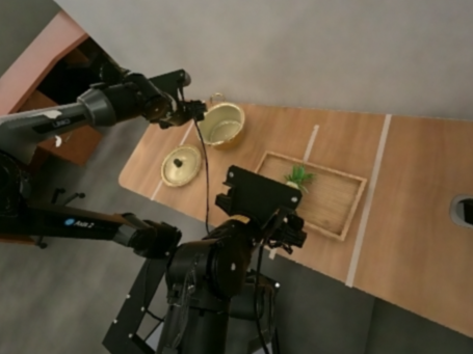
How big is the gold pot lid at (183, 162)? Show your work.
True span: about 16.8 cm
Edge pixels: (163, 182), (197, 149)
Span in pixels = sqrt((197 - 163)^2 + (182 - 149)^2) = 47 px
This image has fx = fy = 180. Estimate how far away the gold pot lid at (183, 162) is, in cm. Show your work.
Distance = focal length * true span / span in pixels = 180 * 16.8 / 47 = 64.3 cm
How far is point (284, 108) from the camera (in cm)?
61.1
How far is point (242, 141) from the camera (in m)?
0.616
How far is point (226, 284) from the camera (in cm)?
16.1
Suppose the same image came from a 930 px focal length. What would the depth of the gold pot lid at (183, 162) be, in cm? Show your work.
Distance = focal length * true span / span in pixels = 930 * 16.8 / 47 = 332.4 cm
